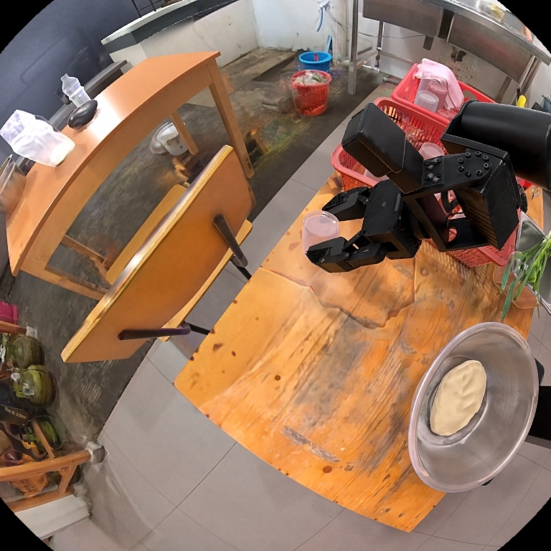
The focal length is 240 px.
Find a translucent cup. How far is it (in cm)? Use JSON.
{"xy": [312, 226], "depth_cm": 33.5}
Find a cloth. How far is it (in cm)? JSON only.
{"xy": [443, 76], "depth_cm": 39.7}
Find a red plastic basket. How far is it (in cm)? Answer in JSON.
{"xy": [396, 105], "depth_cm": 43.8}
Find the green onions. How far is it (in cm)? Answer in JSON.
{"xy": [529, 252], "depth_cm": 29.2}
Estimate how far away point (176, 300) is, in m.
0.384
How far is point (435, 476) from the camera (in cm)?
21.5
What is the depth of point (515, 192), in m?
0.137
